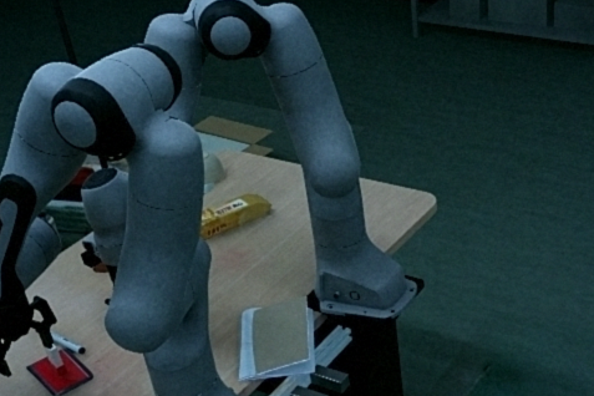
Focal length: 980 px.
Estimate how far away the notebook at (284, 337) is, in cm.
200.0
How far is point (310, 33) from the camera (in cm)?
175.3
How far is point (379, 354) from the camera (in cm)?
216.3
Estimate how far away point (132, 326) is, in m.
1.458
